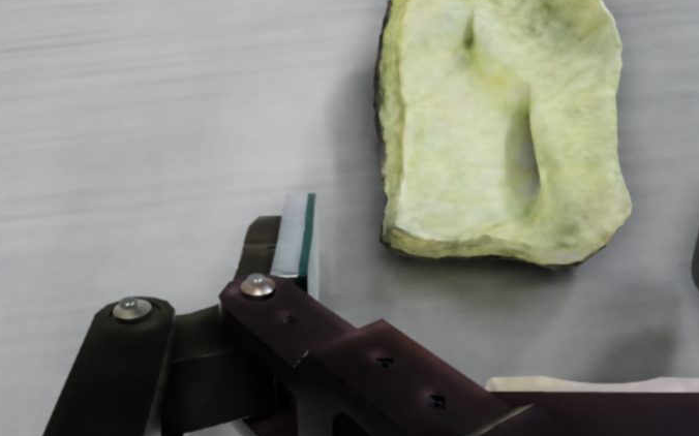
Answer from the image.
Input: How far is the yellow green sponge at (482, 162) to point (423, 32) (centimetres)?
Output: 3.2 centimeters.
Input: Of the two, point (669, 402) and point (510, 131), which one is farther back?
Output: Point (510, 131).
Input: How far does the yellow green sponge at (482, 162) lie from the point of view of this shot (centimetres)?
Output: 16.5 centimeters.
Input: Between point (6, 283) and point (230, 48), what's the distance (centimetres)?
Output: 7.9 centimeters.
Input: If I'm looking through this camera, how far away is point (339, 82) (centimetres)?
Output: 18.7 centimeters.
